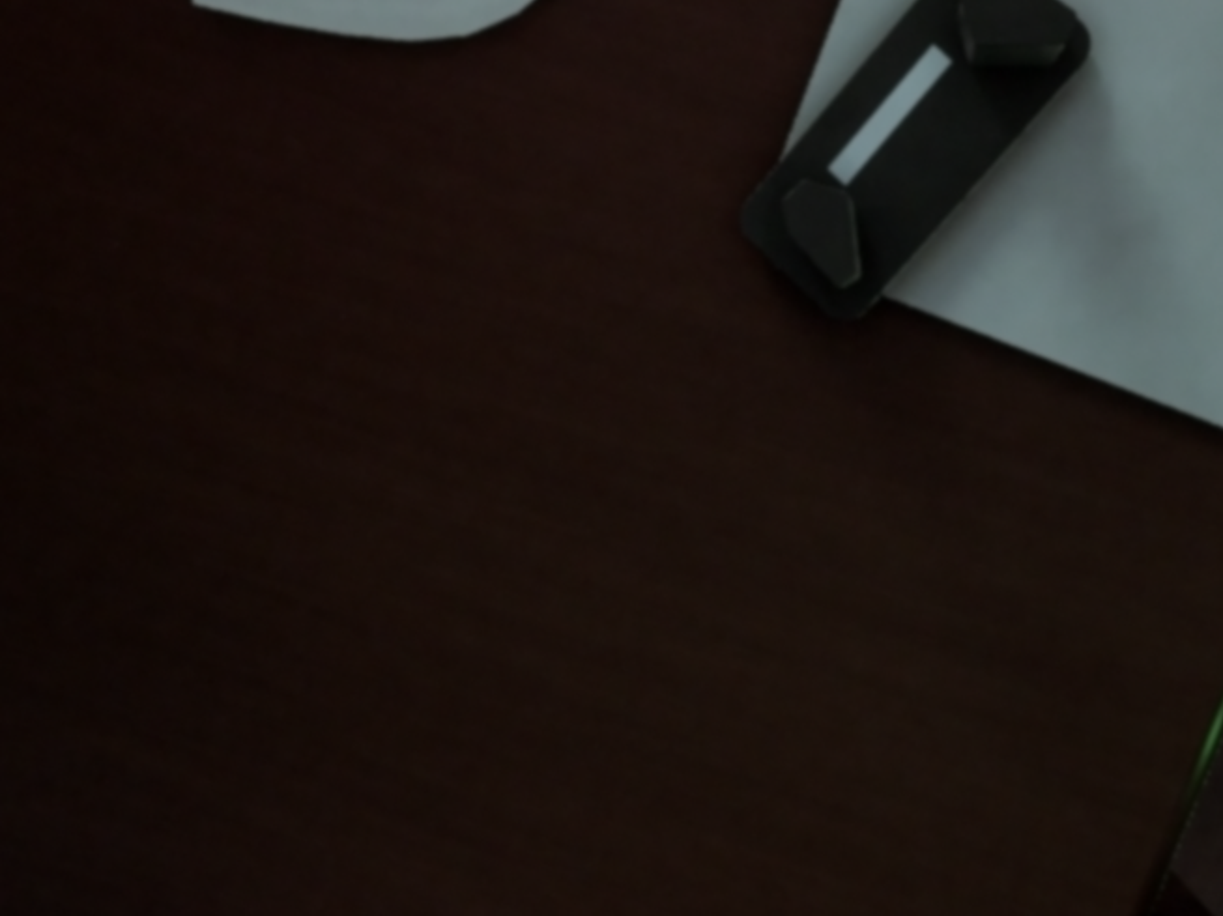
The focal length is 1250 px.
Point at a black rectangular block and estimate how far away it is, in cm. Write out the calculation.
Pixel: (872, 200)
Edges: (852, 75), (976, 184)
Span in the image = sqrt((976 - 852)**2 + (184 - 75)**2) = 165 px
Physical span ~ 6.1 cm
Distance = focal length * physical span / span in the image = 1250 * 6.1 / 165 = 46.2 cm
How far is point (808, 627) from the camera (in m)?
0.513
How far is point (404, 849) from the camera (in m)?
0.553
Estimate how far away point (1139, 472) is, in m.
0.486
